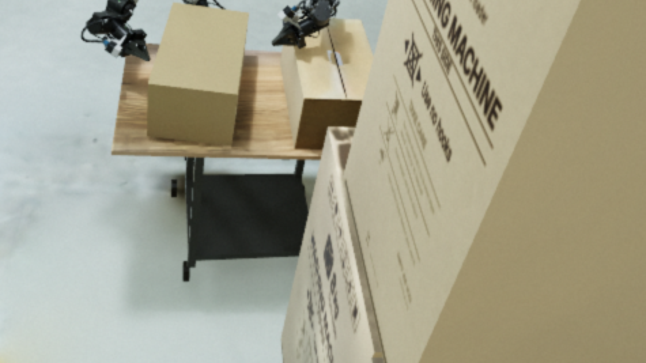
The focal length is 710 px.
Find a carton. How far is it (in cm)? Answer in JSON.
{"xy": [180, 95], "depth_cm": 220.4}
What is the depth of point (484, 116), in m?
0.968
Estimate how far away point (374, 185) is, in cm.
147.0
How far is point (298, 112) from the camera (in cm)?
233.1
